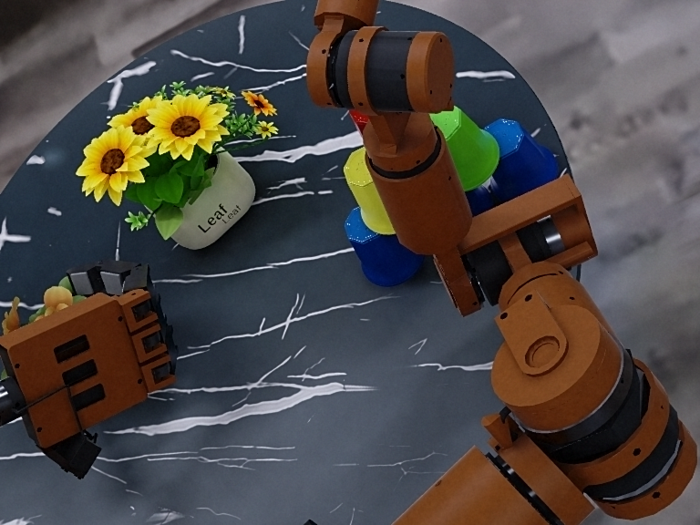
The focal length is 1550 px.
### Under 0.8 metres from the camera, the point at (202, 291)? Reply YES or NO.
NO

### What distance separates the flower pot @ (208, 180) from the camera, in meters?
1.72 metres

### Can you estimate how far the flower pot @ (208, 180) is from the point at (152, 512), in meters?
0.37 metres

### Which one is closer to the lens, the point at (661, 107) or the point at (499, 241), in this image?
the point at (499, 241)

### With the point at (449, 444) as zero, what's the depth of the point at (408, 14), in meters?
0.28 metres

### Report the point-to-point distance between the point at (194, 311) and the point at (499, 241). Answer in meters.
0.44 metres

### Estimate how far from the lens the point at (152, 512) is. Answer in meters.
1.65 metres

